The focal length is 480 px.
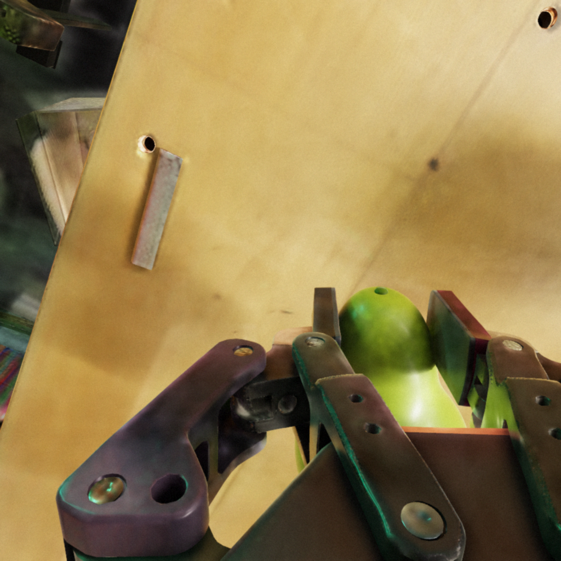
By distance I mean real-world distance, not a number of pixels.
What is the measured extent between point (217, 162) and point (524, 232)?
0.15m

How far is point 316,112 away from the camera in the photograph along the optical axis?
20.9 cm

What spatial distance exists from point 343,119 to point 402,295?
9.2 cm

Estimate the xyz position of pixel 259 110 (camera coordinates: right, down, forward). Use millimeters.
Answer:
(-9, -74, 209)

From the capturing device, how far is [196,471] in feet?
0.26

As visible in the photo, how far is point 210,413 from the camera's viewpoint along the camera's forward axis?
0.10 metres

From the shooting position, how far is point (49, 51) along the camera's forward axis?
0.88 meters

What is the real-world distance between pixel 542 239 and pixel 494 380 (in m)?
0.15

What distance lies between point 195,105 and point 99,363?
0.15 meters

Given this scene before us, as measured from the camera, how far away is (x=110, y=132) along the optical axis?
21.4 cm

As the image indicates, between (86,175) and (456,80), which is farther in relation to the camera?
(86,175)

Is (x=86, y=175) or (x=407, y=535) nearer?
(x=407, y=535)

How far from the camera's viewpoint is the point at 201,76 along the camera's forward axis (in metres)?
0.20

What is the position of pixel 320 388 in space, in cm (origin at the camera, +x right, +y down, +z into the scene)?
(0.8, 2.2, 9.6)

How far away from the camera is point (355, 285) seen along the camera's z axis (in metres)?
0.24

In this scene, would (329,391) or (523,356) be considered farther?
(523,356)

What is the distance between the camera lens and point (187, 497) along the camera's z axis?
0.07 metres
